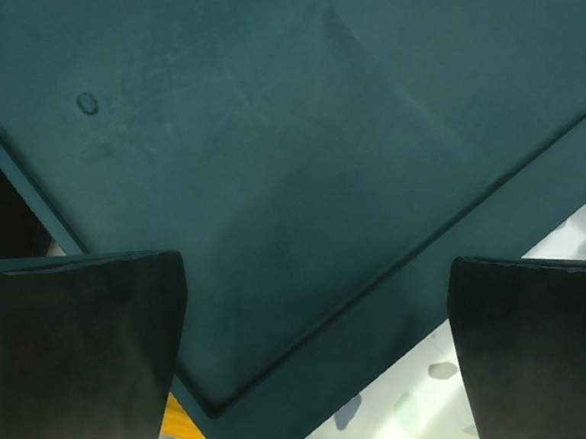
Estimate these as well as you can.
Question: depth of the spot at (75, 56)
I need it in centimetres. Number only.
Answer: 13.9

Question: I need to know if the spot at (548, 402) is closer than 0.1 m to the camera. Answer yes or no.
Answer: yes

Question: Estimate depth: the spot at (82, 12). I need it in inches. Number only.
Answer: 5.5

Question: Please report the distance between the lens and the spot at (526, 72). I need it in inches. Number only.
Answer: 5.6

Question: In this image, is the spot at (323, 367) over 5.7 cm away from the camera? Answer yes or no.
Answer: yes

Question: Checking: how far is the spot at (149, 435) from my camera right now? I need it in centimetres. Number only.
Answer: 9.1

